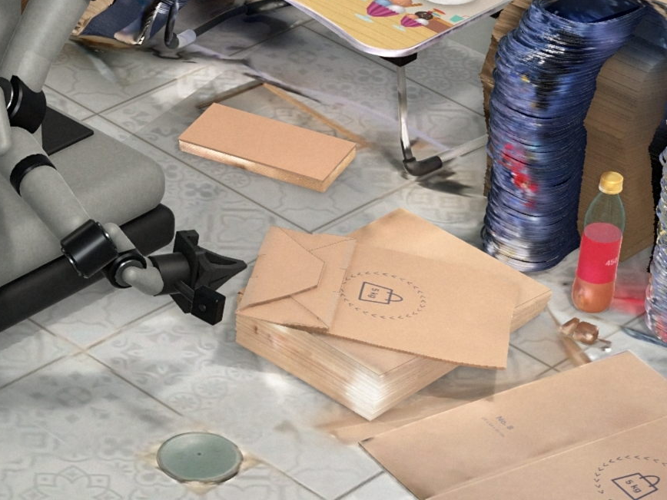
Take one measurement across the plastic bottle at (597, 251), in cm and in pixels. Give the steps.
True size ≈ 5.9 cm
Edge pixels: (580, 249), (619, 255)
Size in the image = √((619 - 580)² + (255 - 249)²) = 39 px
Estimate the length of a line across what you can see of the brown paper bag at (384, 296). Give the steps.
True size ≈ 38.8 cm
Edge pixels: (253, 267), (510, 325)
Size in the image = √((510 - 253)² + (325 - 267)²) = 263 px
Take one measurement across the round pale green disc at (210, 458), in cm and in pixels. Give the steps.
True size ≈ 12.3 cm
Edge pixels: (156, 458), (243, 458)
Size in the image = 243 - 156 = 87 px
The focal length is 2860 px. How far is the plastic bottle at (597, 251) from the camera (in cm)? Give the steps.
Depth = focal length × true size / size in the image = 2860 × 5.9 / 39 = 432.7 cm
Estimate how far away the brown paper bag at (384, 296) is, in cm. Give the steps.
Depth = focal length × true size / size in the image = 2860 × 38.8 / 263 = 421.9 cm
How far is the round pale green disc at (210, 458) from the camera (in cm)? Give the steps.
Depth = focal length × true size / size in the image = 2860 × 12.3 / 87 = 404.3 cm
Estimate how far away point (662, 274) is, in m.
4.28
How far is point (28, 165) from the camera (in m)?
3.97
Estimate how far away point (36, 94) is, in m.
4.05
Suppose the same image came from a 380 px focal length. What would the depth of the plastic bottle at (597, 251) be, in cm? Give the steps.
Depth = focal length × true size / size in the image = 380 × 5.9 / 39 = 57.5 cm
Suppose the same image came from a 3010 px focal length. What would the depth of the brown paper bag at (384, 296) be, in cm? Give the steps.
Depth = focal length × true size / size in the image = 3010 × 38.8 / 263 = 444.1 cm
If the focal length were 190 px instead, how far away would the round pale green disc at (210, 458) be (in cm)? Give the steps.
Depth = focal length × true size / size in the image = 190 × 12.3 / 87 = 26.9 cm
